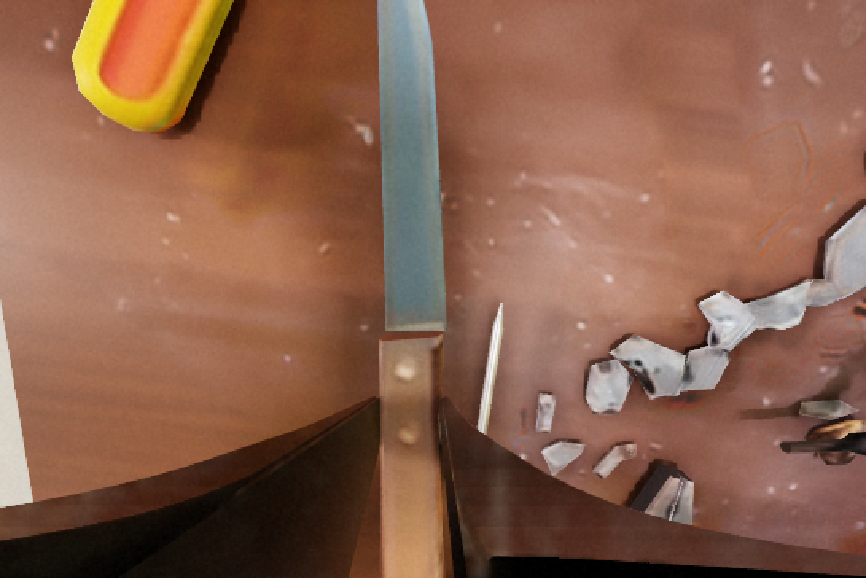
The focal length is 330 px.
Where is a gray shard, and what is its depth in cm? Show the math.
Location: (610, 462)
Edges: (594, 472), (635, 444)
Size in the image = sqrt((635 - 594)^2 + (472 - 444)^2) = 50 px
Actual size: about 2.4 cm
Depth = focal length * actual size / size in the image = 330 * 2.4 / 50 = 15.8 cm
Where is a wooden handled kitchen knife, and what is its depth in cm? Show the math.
Location: (400, 91)
Edges: (385, 318), (447, 318)
Size in the image = 447 - 385 = 62 px
Actual size: about 1.9 cm
Depth = focal length * actual size / size in the image = 330 * 1.9 / 62 = 10.1 cm
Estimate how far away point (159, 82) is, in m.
0.11
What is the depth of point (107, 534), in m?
0.02
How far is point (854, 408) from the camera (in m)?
0.15
